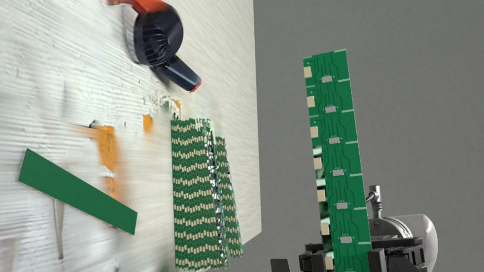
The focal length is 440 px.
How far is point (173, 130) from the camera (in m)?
0.732
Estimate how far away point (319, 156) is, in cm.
29.9
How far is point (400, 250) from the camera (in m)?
0.282
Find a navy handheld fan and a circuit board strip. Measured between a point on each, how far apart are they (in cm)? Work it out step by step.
Navy handheld fan: pixel (154, 18), depth ≈ 58.8 cm
Circuit board strip: pixel (333, 89), depth ≈ 30.2 cm
Difference in the image plane ≈ 22.1 cm
Depth difference = 58.8 − 30.2 = 28.6 cm
Total distance = √(difference in the image plane² + depth difference²) = √(22.1² + 28.6²) = 36.1 cm
